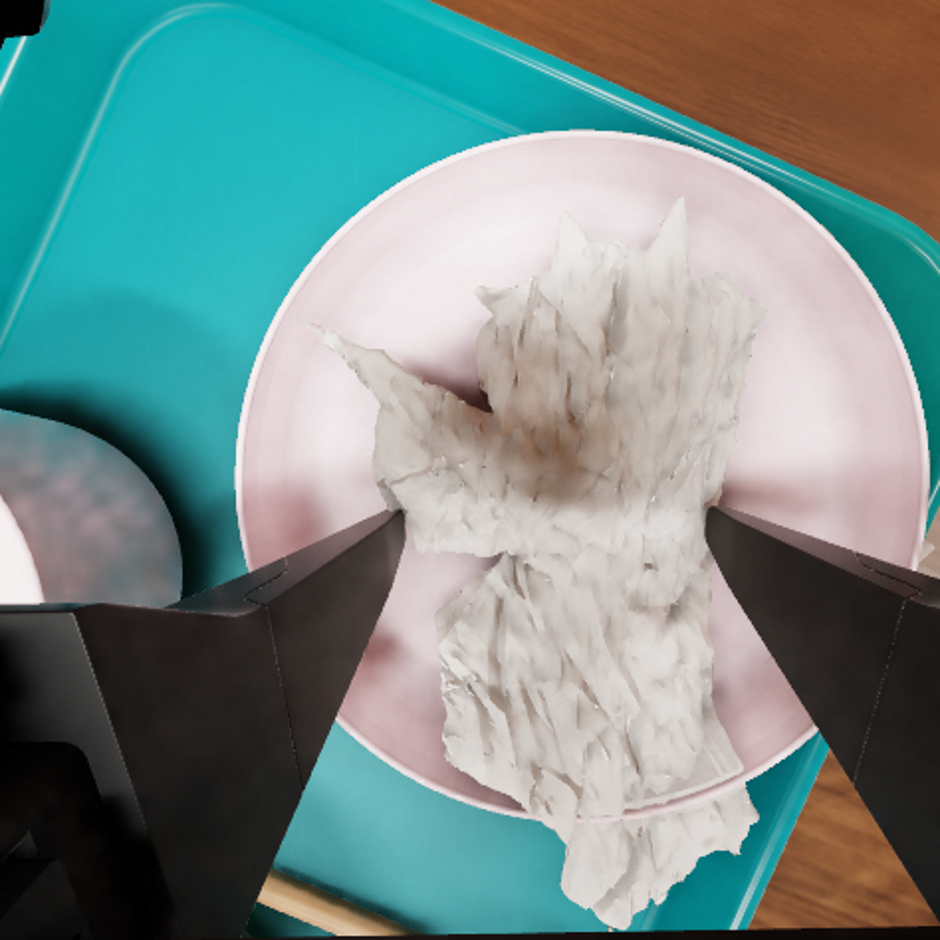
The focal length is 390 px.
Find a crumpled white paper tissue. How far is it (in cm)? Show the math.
Location: (586, 576)
Edges: (519, 283), (715, 850)
Size in pixels = √((715 - 519)² + (850 - 283)²) = 600 px
Actual size ≈ 15.9 cm
Depth = focal length · actual size / size in pixels = 390 · 15.9 / 600 = 10.3 cm
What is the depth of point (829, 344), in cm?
11.6
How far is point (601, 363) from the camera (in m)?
0.094
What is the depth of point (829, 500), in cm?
12.1
